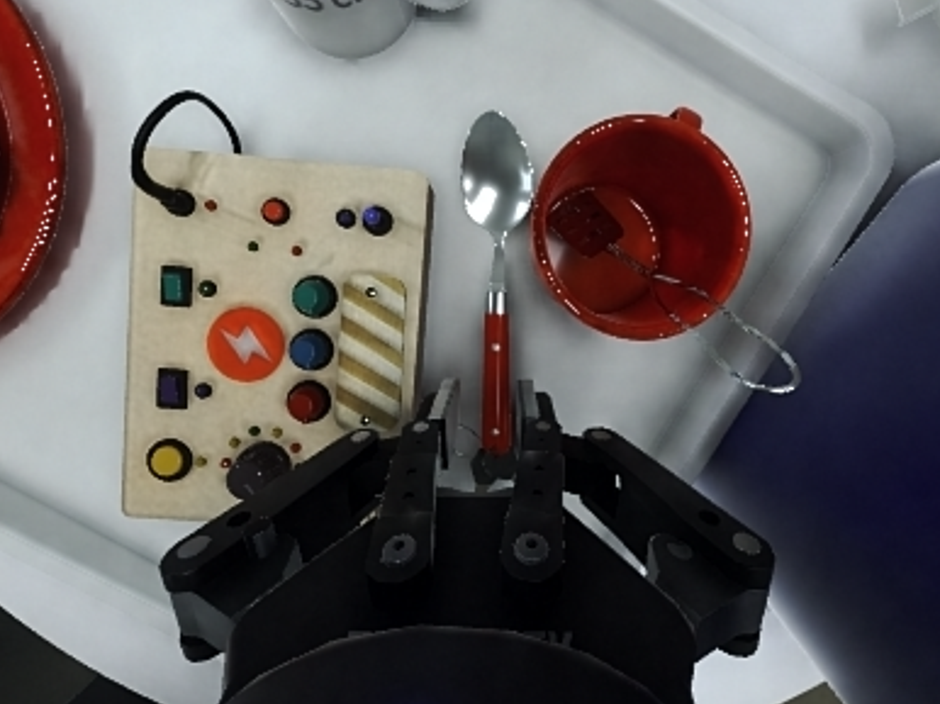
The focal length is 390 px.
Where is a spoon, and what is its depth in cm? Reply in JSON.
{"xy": [493, 171], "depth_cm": 22.5}
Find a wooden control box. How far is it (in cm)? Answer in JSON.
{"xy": [264, 332], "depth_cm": 20.6}
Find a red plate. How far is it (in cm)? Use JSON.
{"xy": [30, 191], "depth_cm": 21.0}
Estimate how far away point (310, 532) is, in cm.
10.5
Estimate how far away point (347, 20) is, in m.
0.20
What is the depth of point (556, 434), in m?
0.13
